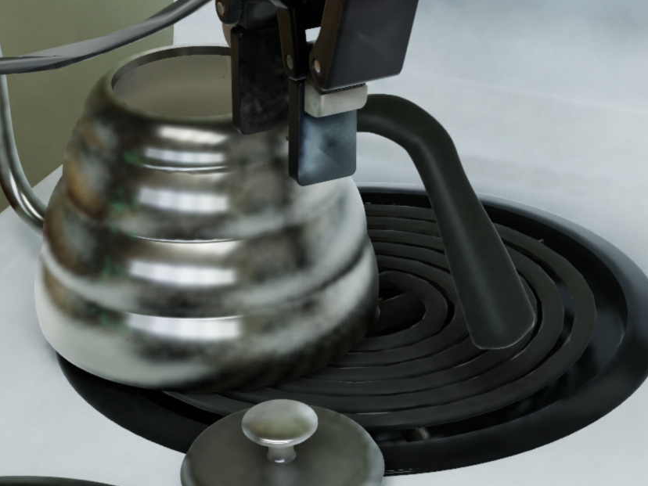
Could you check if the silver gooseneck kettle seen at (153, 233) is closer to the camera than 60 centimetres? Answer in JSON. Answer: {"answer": false}
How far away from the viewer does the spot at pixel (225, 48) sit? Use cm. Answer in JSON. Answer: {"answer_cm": 126}
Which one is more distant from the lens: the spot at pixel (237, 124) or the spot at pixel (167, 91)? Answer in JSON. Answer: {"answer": "spot at pixel (167, 91)"}
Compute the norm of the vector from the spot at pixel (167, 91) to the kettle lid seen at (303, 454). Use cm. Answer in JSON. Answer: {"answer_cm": 19}
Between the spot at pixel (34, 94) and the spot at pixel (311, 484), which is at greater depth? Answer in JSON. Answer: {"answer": "spot at pixel (34, 94)"}
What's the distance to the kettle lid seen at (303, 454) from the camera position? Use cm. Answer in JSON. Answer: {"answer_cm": 117}
